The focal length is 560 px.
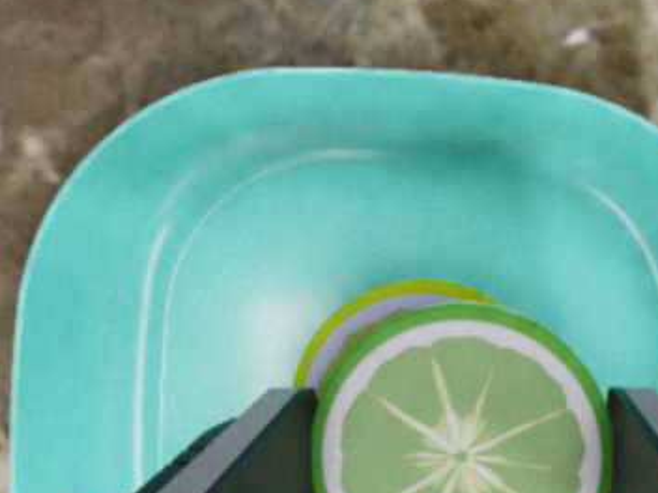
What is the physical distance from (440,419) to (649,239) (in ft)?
0.181

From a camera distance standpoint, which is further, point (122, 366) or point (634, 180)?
point (122, 366)

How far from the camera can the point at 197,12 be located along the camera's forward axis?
0.413 ft

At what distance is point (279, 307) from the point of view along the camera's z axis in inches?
4.92

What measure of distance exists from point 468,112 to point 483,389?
0.050 metres

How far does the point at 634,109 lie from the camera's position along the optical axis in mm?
104

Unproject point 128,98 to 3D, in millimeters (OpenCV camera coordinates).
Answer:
(-40, -32, 132)

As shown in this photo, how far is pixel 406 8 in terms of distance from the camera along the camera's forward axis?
0.375ft

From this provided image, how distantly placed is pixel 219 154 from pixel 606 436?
8.9 centimetres

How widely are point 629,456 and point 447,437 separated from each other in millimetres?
29

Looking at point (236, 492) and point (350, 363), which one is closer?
point (236, 492)

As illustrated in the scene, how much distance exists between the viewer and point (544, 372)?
0.282ft

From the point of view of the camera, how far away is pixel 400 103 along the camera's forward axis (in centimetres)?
10.4

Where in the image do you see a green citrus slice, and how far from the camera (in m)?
(490, 439), 0.090 m

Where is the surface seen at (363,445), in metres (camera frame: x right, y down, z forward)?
(0.007, 0.032, 0.096)

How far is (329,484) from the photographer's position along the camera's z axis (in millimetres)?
97

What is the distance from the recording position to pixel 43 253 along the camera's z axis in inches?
4.46

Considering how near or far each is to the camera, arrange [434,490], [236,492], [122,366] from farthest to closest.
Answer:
[122,366] > [434,490] > [236,492]
